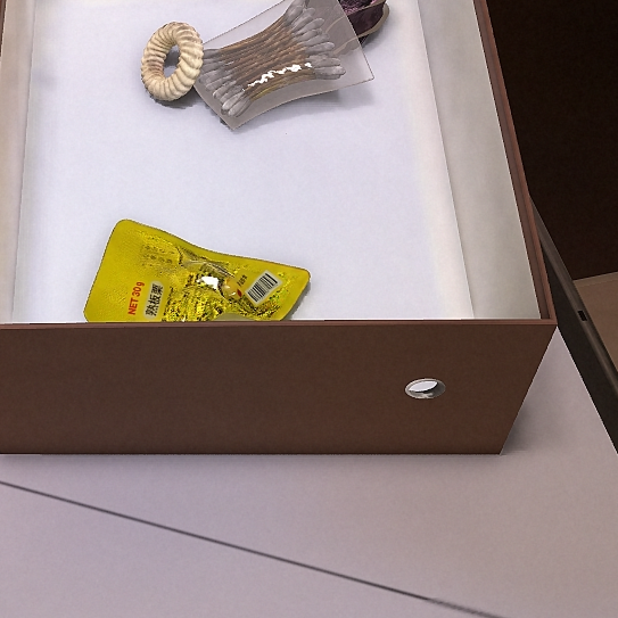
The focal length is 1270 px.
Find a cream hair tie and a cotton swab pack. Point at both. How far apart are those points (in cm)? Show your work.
Cream hair tie: pixel (194, 47), depth ≈ 73.1 cm
Cotton swab pack: pixel (241, 63), depth ≈ 73.1 cm
Gap across the image ≈ 2.9 cm
Depth gap = 73.1 - 73.1 = 0.0 cm
Distance = sqrt(gap across the image^2 + depth gap^2) = sqrt(2.9^2 + 0.0^2) = 2.9 cm
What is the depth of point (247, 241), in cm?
69.8
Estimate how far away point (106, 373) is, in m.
0.56
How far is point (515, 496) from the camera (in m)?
0.61
